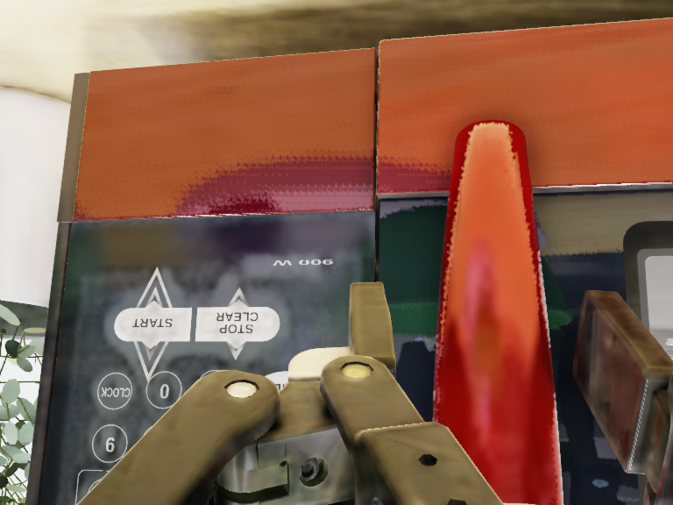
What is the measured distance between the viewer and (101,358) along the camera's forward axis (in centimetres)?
22.5

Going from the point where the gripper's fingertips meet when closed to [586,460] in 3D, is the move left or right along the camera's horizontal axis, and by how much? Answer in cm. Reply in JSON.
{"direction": "right", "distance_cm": 3.1}

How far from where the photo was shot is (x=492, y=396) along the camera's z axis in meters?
0.16

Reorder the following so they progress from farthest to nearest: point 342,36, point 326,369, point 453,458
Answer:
point 342,36 > point 326,369 > point 453,458

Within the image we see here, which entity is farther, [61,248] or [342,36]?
[342,36]

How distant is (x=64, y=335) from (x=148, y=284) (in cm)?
3.0

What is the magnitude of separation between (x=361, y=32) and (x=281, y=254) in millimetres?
95

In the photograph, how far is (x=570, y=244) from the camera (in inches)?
8.04

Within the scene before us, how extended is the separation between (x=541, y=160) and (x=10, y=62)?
8.23 inches

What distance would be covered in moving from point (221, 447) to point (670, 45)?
0.561ft

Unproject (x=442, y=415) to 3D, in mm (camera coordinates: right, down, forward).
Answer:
(22, 34, 160)

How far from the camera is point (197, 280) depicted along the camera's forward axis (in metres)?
0.23

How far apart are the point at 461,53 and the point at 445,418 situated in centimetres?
11.2

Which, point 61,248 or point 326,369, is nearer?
point 326,369

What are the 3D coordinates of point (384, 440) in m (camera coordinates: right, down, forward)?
(0.006, 0.024, 0.098)

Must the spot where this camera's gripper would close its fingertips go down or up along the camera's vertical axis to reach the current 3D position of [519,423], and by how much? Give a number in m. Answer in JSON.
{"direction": "down", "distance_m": 0.019}

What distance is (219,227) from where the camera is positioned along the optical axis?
227 millimetres

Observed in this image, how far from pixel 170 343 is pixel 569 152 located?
124 millimetres

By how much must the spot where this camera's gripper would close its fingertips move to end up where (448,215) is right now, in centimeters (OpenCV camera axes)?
(-0.5, -2.4, 0.8)

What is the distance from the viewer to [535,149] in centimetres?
20.9

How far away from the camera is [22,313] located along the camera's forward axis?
12.63 inches

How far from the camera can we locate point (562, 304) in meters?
0.20

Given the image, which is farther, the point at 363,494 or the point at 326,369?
the point at 326,369

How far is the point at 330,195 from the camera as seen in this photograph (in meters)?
0.22

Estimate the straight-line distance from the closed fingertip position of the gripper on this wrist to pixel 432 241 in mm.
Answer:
45

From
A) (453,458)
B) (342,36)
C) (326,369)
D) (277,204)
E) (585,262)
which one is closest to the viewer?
(453,458)

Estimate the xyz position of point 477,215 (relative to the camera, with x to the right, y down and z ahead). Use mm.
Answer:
(32, -8, 171)
